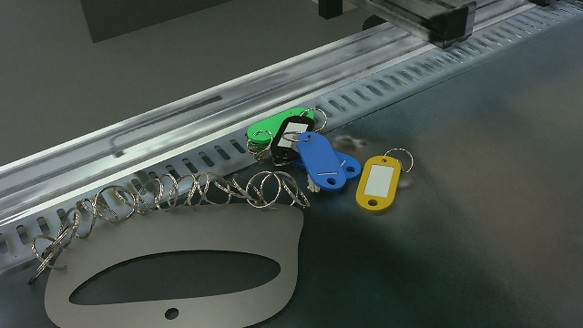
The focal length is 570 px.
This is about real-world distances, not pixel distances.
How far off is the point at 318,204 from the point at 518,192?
0.375 ft

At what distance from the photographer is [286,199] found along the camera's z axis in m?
0.331

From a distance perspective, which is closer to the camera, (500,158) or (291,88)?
(500,158)

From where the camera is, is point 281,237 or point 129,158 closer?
point 281,237

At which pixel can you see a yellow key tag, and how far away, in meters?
[382,184], 0.332 meters

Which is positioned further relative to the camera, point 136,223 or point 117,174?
point 117,174

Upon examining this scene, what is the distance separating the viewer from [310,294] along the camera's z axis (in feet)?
0.909

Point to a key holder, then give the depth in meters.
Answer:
(170, 232), 0.312 meters

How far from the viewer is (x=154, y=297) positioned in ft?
0.924

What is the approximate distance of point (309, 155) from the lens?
0.341m

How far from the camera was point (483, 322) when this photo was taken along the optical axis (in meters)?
0.259

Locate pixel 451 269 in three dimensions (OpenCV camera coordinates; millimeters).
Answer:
(80, 53, 284)

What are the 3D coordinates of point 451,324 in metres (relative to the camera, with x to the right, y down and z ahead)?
(0.073, 0.073, 0.259)

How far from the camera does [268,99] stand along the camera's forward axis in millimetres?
418

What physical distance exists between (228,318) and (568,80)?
0.303 meters

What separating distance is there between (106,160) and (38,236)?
86 mm

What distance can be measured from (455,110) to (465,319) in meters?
0.172

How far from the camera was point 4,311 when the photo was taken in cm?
28.1

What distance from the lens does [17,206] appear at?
1.125 ft
